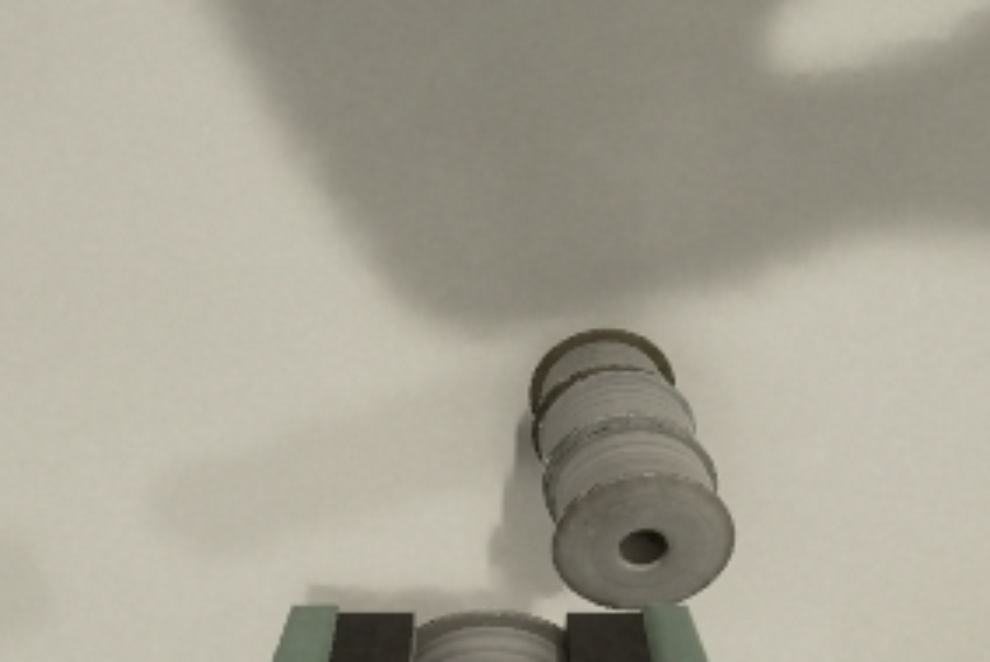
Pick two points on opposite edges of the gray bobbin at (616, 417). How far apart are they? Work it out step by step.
Physical size ≈ 2.1 cm
Edges: (539, 448), (681, 393)
Size in pixels = √((681 - 539)² + (448 - 393)²) = 152 px
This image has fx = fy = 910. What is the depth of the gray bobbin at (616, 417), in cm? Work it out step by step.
Distance from the camera = focal length · physical size / size in pixels = 910 · 2.1 / 152 = 12.6 cm
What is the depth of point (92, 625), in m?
0.17
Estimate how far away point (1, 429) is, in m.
0.14
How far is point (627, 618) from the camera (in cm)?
8.8
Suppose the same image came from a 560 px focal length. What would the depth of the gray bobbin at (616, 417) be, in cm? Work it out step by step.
Distance from the camera = focal length · physical size / size in pixels = 560 · 2.1 / 152 = 7.7 cm
